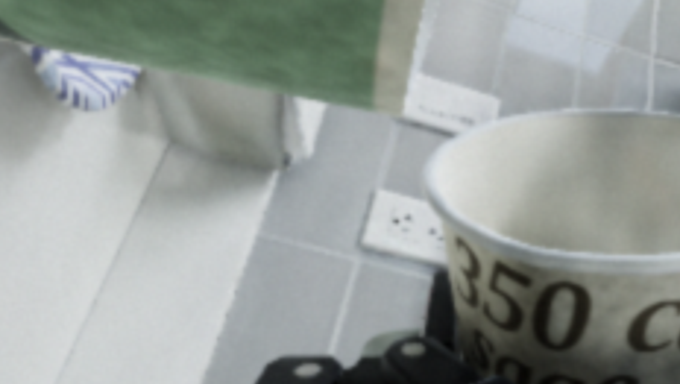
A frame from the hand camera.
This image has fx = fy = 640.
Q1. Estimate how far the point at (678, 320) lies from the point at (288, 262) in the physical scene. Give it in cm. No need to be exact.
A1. 57 centimeters.

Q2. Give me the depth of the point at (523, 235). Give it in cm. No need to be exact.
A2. 17 centimeters.

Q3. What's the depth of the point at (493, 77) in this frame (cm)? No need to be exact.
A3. 79 centimeters.

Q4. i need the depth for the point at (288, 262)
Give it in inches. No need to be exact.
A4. 26 inches.

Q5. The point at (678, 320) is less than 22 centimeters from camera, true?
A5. Yes.

